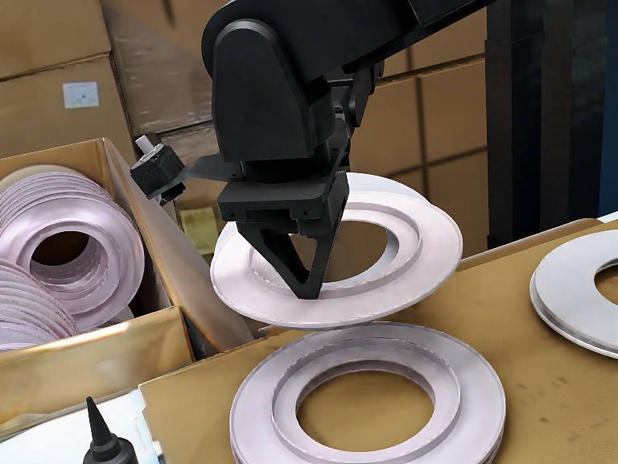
Question: Let me know the depth of the pale pink ring near (91, 218). In mm, please.
Answer: It's roughly 955 millimetres from the lens.

Question: distance camera the spot at (96, 34)
In mm, please.
Answer: Close to 1410 millimetres.

Question: Which is more close to camera, the spot at (148, 451) or the spot at (463, 242)?
Answer: The spot at (148, 451) is the nearer one.

